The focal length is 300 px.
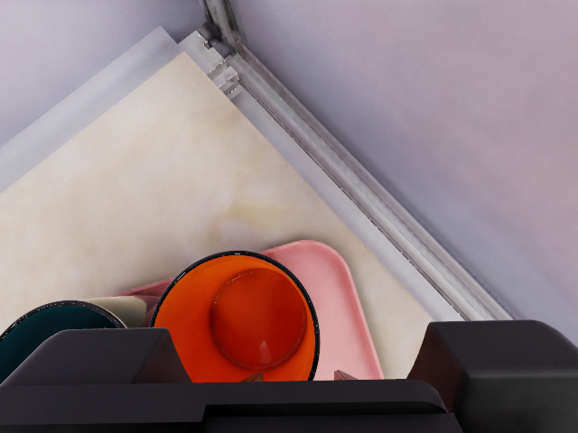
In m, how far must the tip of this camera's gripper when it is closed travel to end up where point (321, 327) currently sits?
0.088

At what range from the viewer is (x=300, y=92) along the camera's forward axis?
0.321 m

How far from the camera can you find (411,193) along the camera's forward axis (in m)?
0.274

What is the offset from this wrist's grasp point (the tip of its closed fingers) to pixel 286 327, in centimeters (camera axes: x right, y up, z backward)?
(-0.6, -0.5, -8.1)

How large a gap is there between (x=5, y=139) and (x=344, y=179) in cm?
32.1

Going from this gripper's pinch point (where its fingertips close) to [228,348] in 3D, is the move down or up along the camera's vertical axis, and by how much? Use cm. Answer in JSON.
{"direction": "down", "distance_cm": 2.1}

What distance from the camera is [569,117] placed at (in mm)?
119

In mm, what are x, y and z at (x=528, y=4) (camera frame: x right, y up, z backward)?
(82, 73, -104)

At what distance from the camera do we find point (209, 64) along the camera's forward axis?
12.04 inches

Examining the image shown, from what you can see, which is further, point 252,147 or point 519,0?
point 252,147

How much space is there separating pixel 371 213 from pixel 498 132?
0.500 feet

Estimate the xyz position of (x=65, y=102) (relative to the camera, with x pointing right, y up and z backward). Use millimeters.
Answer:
(-213, 109, -289)

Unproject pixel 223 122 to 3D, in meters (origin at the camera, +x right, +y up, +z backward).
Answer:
(-0.059, 0.085, -0.274)

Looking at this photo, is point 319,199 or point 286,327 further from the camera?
point 319,199

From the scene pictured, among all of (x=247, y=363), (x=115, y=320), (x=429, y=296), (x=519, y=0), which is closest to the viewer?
(x=519, y=0)

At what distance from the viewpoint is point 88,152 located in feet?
0.908

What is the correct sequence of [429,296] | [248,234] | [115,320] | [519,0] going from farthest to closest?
[429,296] > [248,234] > [115,320] > [519,0]

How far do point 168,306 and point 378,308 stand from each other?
155 millimetres

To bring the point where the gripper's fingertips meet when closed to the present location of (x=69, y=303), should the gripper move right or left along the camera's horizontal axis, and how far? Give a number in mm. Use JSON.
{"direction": "left", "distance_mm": 122}

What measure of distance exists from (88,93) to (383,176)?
0.964 ft

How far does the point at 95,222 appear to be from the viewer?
10.39 inches

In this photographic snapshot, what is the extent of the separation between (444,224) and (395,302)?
8.4 cm

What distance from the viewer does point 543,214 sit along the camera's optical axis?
6.46 inches

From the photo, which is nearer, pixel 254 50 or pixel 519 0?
pixel 519 0

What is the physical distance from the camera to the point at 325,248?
0.232 meters

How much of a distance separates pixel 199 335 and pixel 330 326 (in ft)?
0.316

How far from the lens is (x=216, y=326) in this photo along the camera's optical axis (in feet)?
0.761
